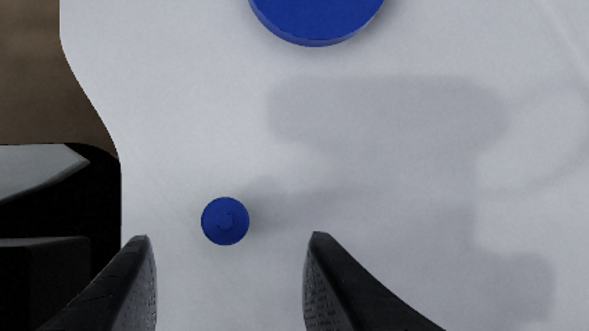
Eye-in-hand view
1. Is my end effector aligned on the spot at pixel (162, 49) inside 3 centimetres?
No.
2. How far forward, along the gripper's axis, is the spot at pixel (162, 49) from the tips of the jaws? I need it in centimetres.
Approximately 8.7 centimetres.
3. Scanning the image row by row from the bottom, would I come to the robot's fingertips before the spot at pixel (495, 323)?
No.
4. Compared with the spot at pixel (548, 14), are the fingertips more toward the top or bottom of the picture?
Bottom.
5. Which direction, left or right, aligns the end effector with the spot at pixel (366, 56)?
Right.
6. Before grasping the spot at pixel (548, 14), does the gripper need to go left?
No.
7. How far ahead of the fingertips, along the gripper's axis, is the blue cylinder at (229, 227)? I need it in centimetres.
Approximately 1.2 centimetres.
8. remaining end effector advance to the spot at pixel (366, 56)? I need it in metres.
Approximately 0.084 metres.
